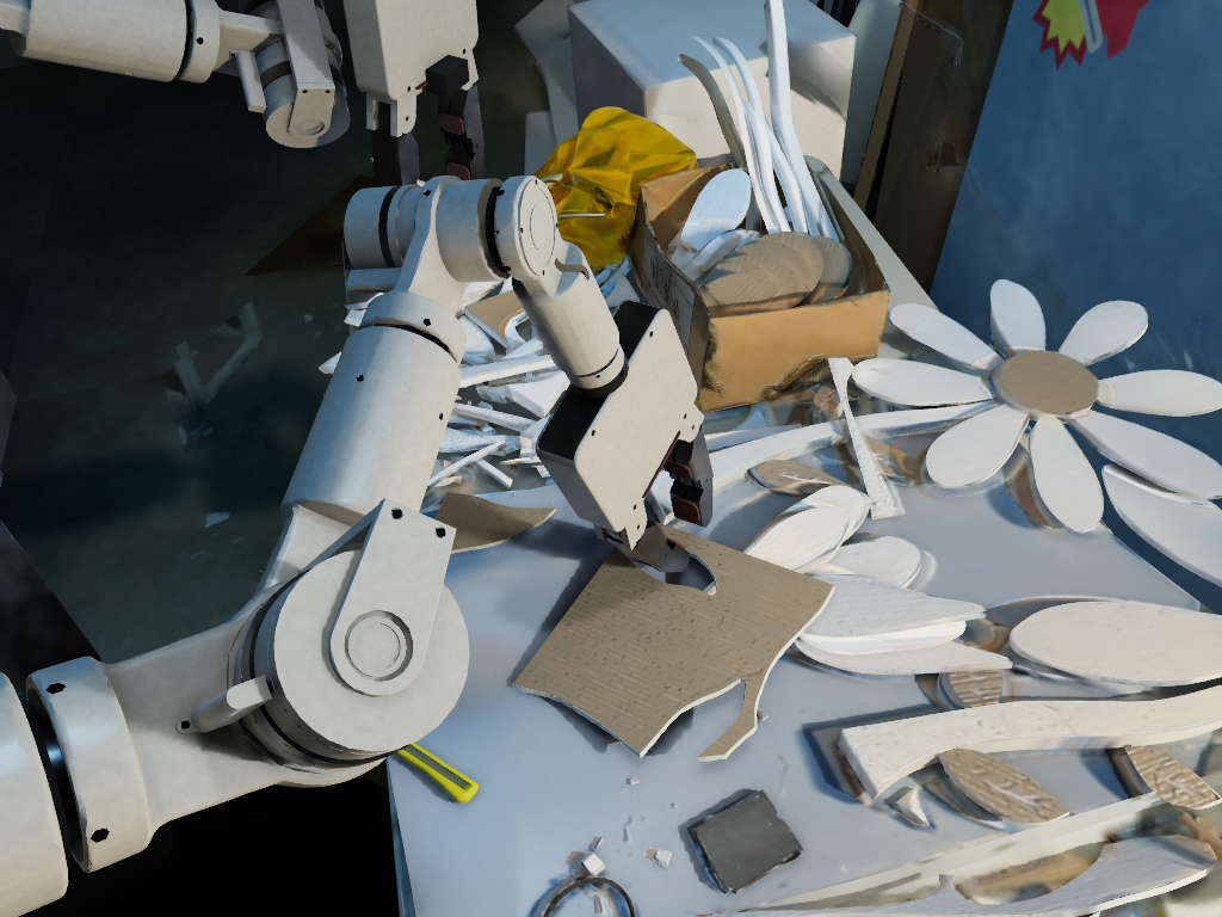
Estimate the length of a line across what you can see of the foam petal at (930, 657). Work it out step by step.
True size: about 18.2 cm
Endpoints: (805, 654), (1010, 659)
Size in pixels = sqrt((1010 - 805)^2 + (659 - 654)^2) = 205 px
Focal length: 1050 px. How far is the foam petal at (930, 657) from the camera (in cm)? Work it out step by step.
Depth = focal length * true size / size in pixels = 1050 * 18.2 / 205 = 93.2 cm
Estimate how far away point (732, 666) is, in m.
0.935
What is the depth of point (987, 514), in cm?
109.8
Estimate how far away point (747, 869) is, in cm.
83.4
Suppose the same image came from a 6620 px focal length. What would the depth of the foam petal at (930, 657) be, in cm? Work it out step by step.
Depth = focal length * true size / size in pixels = 6620 * 18.2 / 205 = 587.7 cm
